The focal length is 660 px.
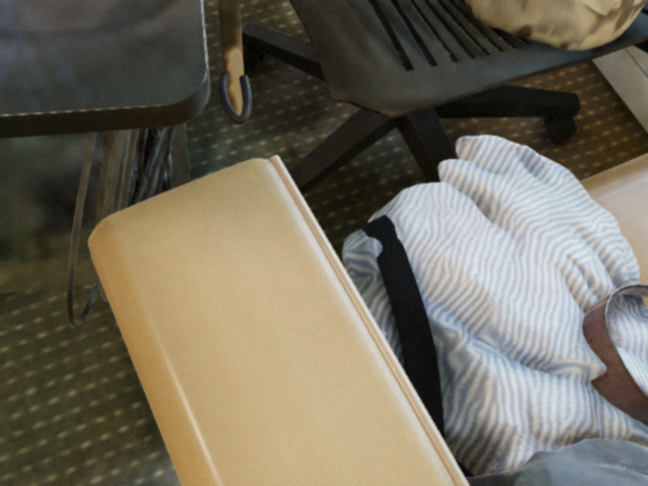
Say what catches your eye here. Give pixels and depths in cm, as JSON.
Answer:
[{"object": "brown belt", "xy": [619, 383], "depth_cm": 45.5}, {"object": "black chair", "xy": [339, 60], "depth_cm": 63.2}]

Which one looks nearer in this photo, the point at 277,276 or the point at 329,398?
the point at 329,398

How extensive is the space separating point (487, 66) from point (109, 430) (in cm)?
65.4

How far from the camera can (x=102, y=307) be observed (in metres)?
0.952

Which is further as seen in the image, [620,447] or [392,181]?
[392,181]

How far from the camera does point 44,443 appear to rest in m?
0.866

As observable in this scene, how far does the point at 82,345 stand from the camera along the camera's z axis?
925 millimetres

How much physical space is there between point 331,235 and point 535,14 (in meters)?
0.484

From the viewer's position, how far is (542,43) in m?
0.668

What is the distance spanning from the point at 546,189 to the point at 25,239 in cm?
59.4

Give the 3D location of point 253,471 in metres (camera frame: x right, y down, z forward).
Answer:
(-0.027, 0.088, 0.256)

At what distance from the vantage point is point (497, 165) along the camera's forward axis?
0.591 meters

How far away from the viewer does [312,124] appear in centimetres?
111.7

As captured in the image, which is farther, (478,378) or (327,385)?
(478,378)

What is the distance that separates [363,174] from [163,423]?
842 millimetres

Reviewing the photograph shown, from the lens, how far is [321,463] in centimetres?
25.8

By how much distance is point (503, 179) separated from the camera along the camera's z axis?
565mm

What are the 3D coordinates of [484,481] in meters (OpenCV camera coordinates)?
(0.097, 0.144, 0.400)
